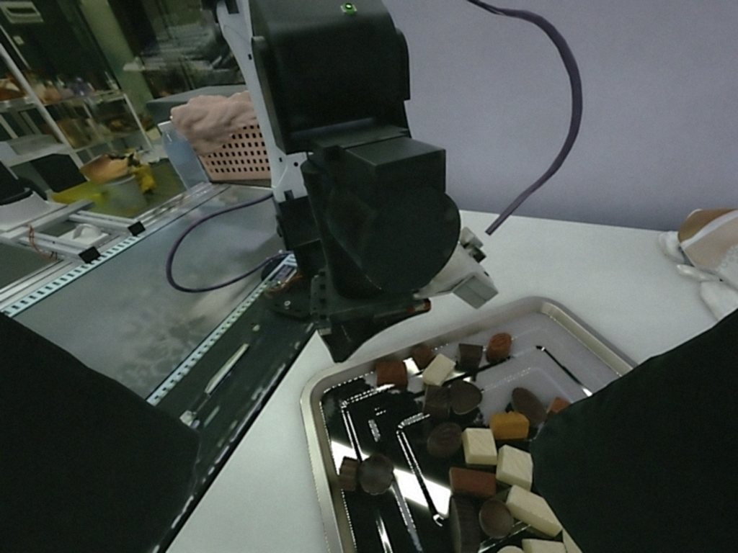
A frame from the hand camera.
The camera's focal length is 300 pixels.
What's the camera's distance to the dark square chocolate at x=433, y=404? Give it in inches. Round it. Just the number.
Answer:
12
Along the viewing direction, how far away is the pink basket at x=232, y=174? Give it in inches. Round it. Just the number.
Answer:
34
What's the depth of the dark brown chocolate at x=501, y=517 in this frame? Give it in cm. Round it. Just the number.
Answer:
23
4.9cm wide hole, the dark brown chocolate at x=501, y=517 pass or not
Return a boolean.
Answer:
true
